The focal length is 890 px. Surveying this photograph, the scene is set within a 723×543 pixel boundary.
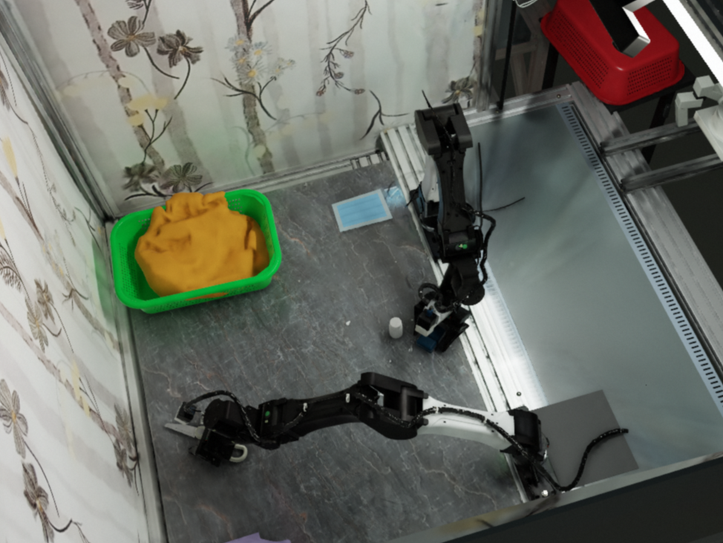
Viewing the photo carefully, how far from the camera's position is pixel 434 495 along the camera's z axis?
71.43 inches

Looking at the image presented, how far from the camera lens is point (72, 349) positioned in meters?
1.69

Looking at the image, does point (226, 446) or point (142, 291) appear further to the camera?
point (142, 291)

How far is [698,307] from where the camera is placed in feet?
6.59

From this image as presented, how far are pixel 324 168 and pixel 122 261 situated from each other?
0.57 m

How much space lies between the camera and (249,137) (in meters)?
2.19

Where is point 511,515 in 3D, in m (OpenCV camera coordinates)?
(0.146, 0.237, 0.864)

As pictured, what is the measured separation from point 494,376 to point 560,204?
48.6cm

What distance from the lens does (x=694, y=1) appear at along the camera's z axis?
120.4cm

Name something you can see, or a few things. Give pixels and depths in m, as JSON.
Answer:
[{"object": "blue face mask", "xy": [361, 209], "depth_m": 2.190}, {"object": "green basket", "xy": [153, 301], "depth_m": 1.968}, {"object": "red basket", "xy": [617, 79], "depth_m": 2.267}]

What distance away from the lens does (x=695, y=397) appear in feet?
6.19

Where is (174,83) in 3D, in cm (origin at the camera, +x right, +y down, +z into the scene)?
(-41.6, -41.7, 196.8)

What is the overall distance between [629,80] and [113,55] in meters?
1.27

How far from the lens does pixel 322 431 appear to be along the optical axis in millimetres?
1898

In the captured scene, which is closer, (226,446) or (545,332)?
(226,446)

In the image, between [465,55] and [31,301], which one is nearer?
[31,301]

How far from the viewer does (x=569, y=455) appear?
1833 mm

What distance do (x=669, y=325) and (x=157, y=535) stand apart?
3.909ft
